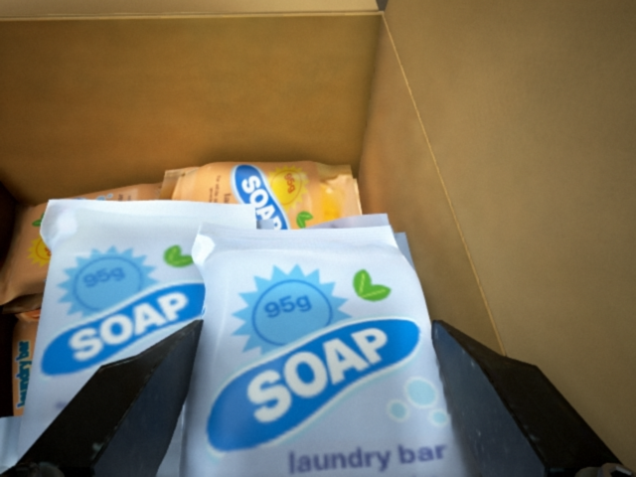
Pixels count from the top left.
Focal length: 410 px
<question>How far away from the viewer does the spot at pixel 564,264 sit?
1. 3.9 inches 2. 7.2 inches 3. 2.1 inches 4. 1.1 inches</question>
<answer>1</answer>
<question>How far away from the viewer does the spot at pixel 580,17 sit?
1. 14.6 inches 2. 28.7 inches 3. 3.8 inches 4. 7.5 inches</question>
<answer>3</answer>
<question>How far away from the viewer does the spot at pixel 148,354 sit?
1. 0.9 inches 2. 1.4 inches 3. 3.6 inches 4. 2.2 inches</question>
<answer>3</answer>
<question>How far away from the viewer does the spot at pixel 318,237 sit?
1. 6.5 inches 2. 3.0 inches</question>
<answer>1</answer>
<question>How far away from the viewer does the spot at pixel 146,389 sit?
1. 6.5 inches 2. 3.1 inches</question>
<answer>2</answer>
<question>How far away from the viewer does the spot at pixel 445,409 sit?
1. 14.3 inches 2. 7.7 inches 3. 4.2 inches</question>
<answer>3</answer>
